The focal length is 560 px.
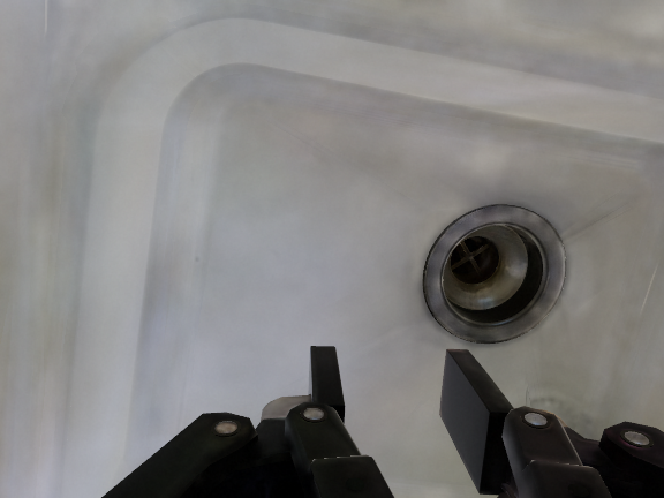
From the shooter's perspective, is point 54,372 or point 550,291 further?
point 550,291

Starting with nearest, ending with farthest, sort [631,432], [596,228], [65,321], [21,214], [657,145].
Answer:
[631,432], [21,214], [65,321], [657,145], [596,228]

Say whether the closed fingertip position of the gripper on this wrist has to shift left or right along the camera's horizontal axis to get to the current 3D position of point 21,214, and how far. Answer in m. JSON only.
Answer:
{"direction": "left", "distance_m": 0.130}

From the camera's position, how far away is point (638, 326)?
459 millimetres

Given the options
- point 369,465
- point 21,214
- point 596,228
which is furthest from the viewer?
point 596,228

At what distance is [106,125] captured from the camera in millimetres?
224

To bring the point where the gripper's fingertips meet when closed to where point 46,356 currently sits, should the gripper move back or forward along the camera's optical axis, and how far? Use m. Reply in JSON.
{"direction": "forward", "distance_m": 0.050}

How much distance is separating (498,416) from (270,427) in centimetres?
5.2

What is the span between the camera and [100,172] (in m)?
0.227

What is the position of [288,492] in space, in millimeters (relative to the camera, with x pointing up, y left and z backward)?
(-50, 9, -114)

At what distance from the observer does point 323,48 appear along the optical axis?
26.7 centimetres

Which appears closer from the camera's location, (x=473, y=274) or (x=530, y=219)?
(x=530, y=219)

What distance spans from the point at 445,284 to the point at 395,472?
16.5cm

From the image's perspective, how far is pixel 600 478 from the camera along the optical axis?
0.096m

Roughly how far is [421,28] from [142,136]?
0.510ft

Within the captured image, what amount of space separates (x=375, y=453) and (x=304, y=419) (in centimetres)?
38.2

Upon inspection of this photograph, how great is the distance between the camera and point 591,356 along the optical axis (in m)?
0.472

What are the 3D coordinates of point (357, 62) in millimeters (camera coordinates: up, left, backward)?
(96, -13, -290)

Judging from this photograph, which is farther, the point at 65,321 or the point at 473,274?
the point at 473,274

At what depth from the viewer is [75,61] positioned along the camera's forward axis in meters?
0.191

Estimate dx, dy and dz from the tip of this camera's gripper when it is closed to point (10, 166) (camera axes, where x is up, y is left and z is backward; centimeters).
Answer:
(6.8, 13.0, -2.4)

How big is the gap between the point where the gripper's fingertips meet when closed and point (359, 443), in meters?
0.324

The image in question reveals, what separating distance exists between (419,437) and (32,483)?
1.051 ft

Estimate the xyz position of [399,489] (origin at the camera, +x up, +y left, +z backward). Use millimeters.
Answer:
(-205, -57, -480)

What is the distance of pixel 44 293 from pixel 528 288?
15.00 inches

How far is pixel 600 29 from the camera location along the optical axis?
0.230 meters

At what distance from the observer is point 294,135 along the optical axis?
0.396 m
